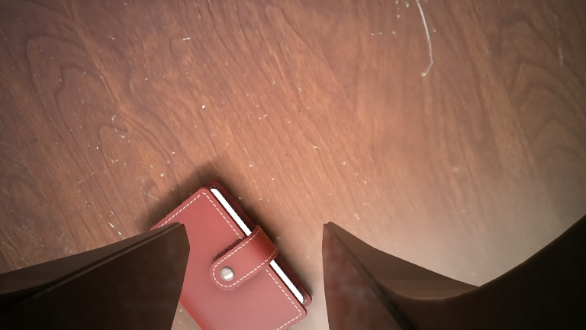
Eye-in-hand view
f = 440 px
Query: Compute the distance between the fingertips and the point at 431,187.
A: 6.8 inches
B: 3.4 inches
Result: A
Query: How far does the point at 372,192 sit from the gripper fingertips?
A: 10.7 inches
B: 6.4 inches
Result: B
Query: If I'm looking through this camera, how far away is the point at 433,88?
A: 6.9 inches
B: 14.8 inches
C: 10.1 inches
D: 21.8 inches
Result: C
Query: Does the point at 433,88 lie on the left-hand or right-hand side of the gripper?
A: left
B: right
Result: B
